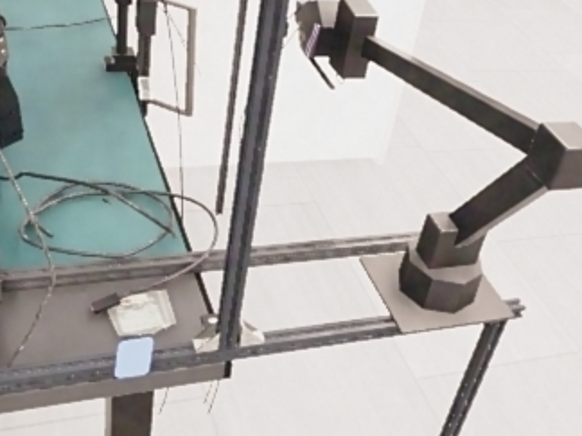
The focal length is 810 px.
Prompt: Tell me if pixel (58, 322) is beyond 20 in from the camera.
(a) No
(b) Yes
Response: b

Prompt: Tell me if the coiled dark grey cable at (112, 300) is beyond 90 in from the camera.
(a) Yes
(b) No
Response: b

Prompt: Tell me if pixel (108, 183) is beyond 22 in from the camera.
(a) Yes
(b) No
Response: a

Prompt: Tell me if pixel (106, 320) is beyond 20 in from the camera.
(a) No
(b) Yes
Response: b

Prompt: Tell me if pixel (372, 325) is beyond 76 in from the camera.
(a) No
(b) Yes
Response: a

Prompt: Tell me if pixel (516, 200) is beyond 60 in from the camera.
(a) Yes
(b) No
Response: b

